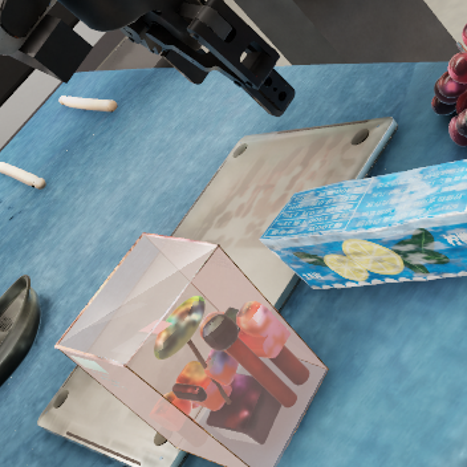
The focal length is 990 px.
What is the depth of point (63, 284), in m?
0.960
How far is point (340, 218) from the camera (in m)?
0.581
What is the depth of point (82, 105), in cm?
132.2
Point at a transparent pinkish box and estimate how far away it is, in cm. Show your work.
Position in the image: (207, 385)
Endpoints: (110, 273), (296, 429)
Apparent size = √((296 − 110)² + (429 − 273)²) = 243 px
Physical size ≈ 13.8 cm
Distance = focal length × physical size ÷ apparent size = 990 × 13.8 ÷ 243 = 56.2 cm
